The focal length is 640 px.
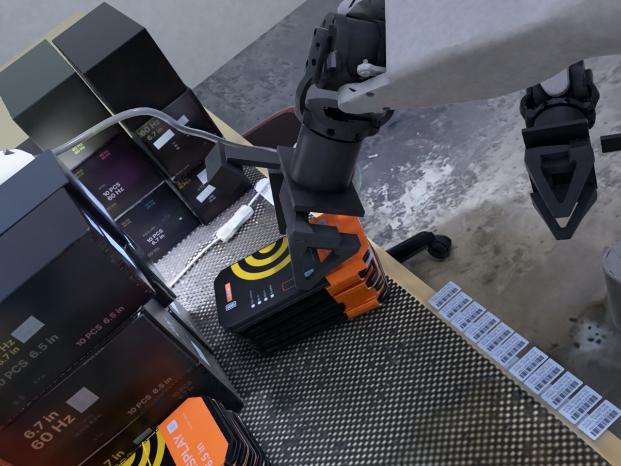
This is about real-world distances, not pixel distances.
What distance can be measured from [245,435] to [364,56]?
370 millimetres

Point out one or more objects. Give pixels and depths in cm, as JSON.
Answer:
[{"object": "black box", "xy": [237, 310], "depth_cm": 64.5}, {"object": "barcode sticker", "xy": [551, 373], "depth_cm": 55.8}]

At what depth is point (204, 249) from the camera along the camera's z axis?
2.877 feet

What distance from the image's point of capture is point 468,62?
0.45m

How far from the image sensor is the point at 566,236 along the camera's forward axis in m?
0.66

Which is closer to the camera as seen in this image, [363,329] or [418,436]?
[418,436]

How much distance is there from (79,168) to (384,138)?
4.657 ft

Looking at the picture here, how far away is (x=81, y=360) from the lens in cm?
54.9

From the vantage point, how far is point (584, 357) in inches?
52.48

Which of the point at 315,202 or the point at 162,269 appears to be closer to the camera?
the point at 315,202

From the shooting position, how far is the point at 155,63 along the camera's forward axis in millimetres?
769

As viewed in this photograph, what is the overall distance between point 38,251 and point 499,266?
1262 millimetres

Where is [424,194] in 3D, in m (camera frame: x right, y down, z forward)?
(0.329, -0.111, 1.846)

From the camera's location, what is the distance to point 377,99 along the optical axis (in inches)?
19.84

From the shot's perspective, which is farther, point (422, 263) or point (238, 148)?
point (422, 263)

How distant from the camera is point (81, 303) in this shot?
527 millimetres

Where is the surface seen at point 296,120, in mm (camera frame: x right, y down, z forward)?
(-32, -261, 1483)

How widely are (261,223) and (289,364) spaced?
24.1 cm
